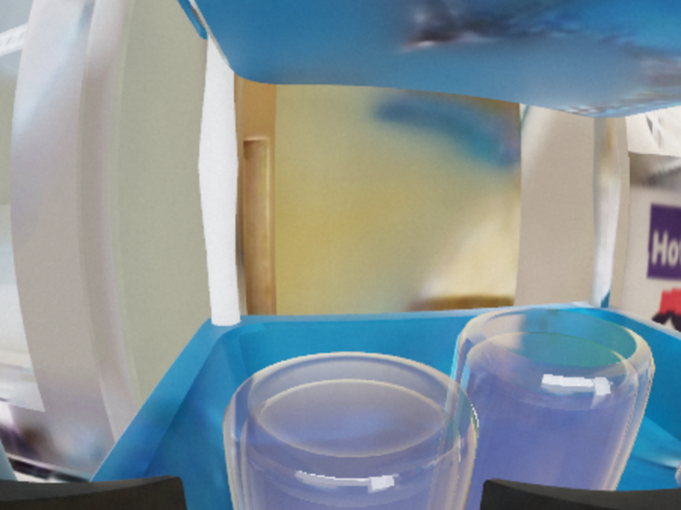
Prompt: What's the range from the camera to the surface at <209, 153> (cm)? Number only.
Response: 27.3

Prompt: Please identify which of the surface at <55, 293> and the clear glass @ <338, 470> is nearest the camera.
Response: clear glass @ <338, 470>

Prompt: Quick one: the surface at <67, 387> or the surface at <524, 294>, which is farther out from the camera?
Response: surface at <524, 294>

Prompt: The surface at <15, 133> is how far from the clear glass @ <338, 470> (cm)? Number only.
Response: 25.7

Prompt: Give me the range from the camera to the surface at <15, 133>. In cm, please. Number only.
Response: 16.5

